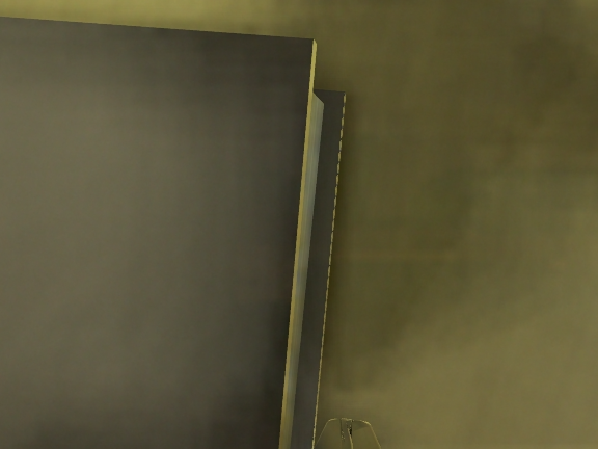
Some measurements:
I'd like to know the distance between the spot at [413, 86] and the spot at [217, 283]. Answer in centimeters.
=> roughly 5.6 cm
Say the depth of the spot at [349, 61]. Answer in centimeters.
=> The camera is 10.2 cm from the spot at [349, 61].
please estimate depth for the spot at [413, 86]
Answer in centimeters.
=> The depth is 10.0 cm.
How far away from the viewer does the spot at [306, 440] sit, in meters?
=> Maybe 0.106 m.
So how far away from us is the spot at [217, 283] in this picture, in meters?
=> 0.067 m, roughly.
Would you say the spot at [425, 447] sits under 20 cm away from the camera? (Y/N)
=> Y
